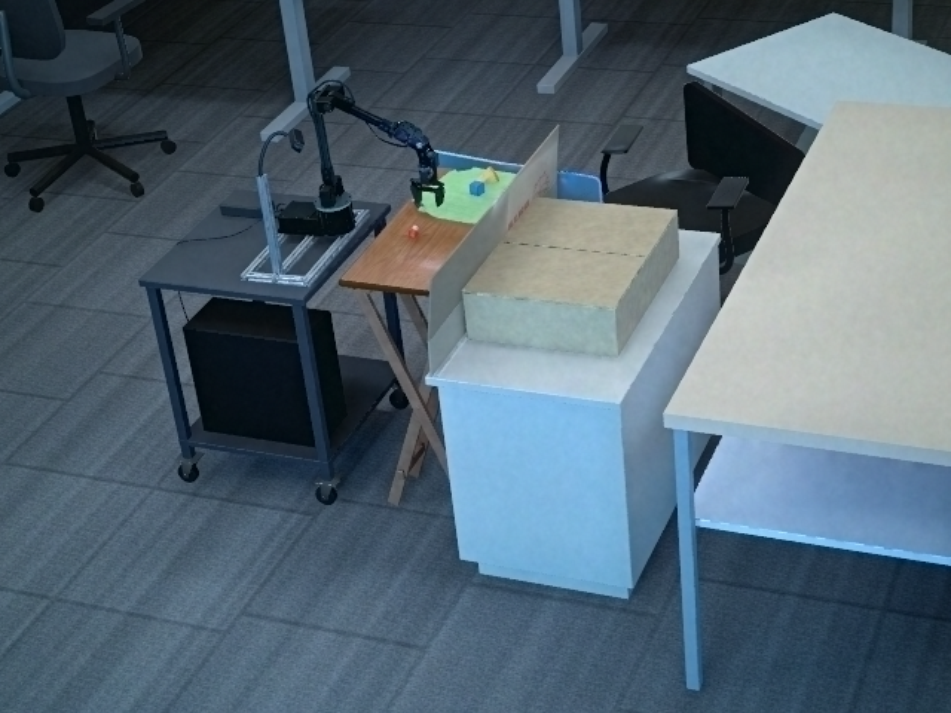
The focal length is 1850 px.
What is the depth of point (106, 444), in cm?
529.3
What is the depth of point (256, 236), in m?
4.883
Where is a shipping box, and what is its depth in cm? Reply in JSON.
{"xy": [598, 253], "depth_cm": 445.8}
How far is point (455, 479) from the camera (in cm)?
445.1
